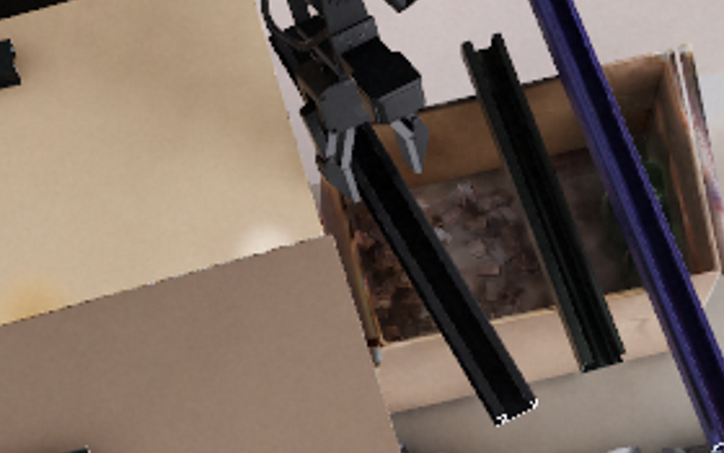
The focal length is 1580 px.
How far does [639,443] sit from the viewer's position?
1546 mm

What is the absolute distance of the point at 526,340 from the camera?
1.458 metres

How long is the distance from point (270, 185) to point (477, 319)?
8.55 inches

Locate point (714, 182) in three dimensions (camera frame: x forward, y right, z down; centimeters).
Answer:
(145.2, 31.6, -4.0)

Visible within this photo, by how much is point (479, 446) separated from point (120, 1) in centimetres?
55.0

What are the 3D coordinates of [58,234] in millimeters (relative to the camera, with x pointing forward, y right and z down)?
(1389, -269, 7)

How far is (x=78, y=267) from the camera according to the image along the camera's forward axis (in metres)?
1.375

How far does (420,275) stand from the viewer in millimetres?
1393

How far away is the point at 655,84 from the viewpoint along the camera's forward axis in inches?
61.63

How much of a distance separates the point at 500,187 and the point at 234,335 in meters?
0.403

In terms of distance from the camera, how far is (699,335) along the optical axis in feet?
4.558

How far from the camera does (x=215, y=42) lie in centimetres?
146.9

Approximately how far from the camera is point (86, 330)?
4.431 ft
